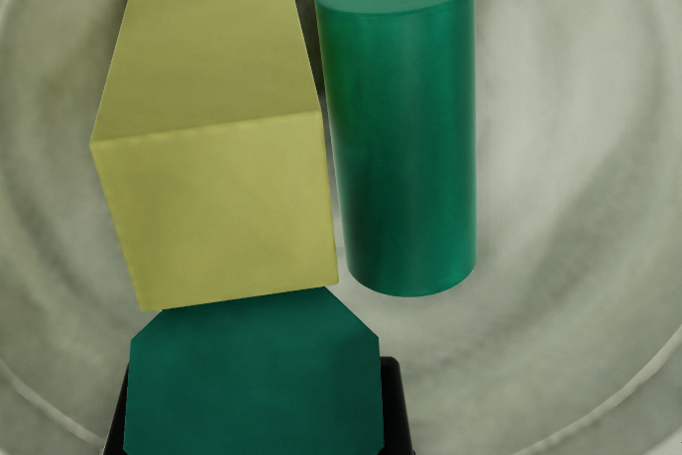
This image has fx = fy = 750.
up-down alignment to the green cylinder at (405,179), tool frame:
0.04 m up
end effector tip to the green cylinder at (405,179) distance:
0.05 m
